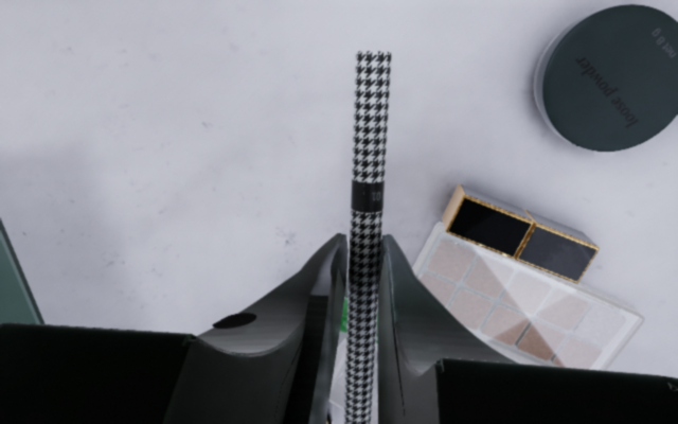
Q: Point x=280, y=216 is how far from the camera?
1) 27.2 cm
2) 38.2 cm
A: 1
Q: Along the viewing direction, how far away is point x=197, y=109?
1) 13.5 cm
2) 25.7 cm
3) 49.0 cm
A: 2
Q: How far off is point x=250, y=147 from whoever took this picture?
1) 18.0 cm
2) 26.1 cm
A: 2
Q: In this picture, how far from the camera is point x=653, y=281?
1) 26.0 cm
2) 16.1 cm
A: 1
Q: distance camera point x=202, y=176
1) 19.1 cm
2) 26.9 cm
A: 2
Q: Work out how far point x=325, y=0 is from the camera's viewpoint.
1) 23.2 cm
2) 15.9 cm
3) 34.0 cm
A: 1
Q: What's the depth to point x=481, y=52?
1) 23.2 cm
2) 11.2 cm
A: 1
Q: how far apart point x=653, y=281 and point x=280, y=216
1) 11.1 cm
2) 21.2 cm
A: 2
